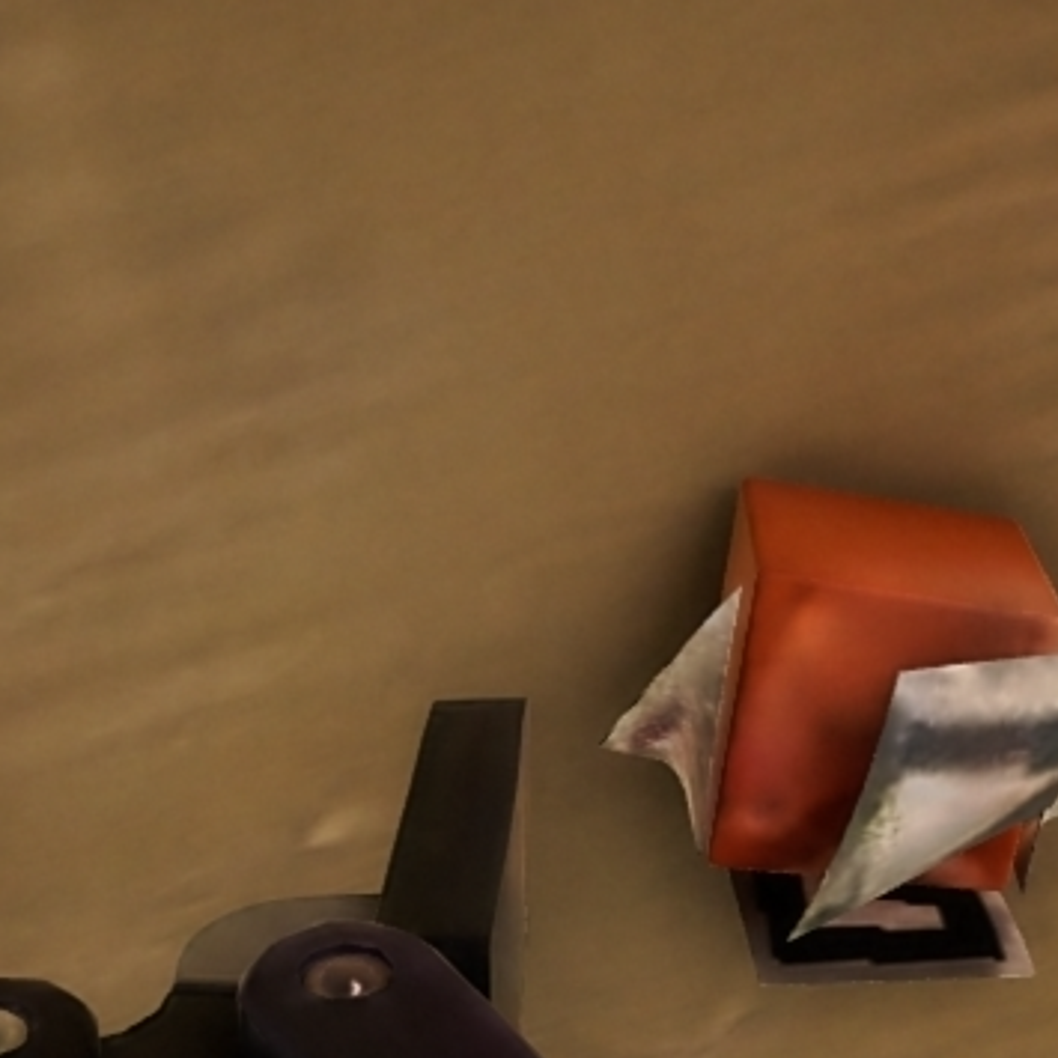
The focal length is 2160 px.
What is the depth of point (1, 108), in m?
0.193
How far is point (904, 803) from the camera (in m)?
0.183
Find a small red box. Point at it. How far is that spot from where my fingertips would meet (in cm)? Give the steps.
Where the fingertips would meet: pixel (972, 780), depth ~ 17.2 cm
Small red box: pixel (907, 636), depth ~ 18.8 cm
Ahead = object depth - fingertip depth = 18.8 - 17.2 = 1.6 cm
Right of the fingertips ~ -0.4 cm
Down from the fingertips ~ -1.2 cm
Distance = sqrt(ahead**2 + right**2 + down**2) = sqrt(1.6**2 + (-0.4)**2 + (-1.2)**2) = 2.0 cm
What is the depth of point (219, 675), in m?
0.216
